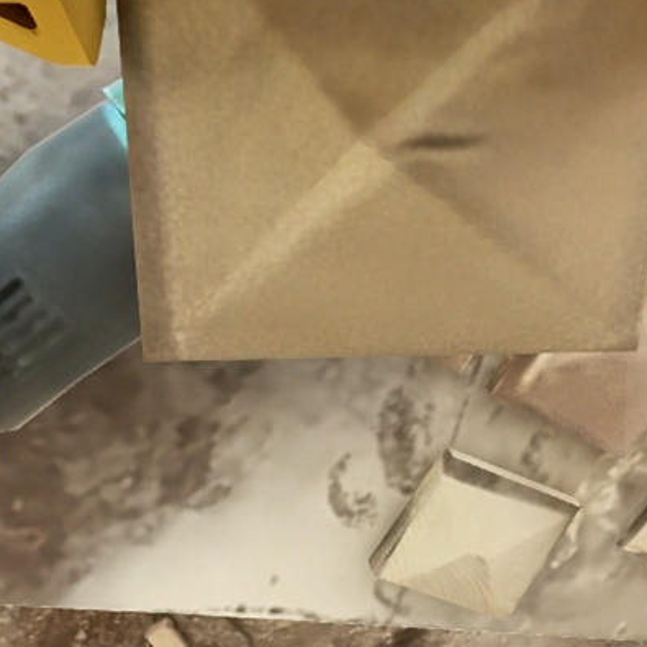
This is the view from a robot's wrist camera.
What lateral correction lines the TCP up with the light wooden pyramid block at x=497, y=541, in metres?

right by 0.081

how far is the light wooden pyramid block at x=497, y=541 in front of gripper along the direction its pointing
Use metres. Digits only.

0.130

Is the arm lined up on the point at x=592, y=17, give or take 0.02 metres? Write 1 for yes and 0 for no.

0

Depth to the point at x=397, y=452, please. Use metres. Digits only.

0.294

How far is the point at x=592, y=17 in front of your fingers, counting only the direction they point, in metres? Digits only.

0.026

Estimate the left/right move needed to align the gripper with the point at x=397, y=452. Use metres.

right by 0.037

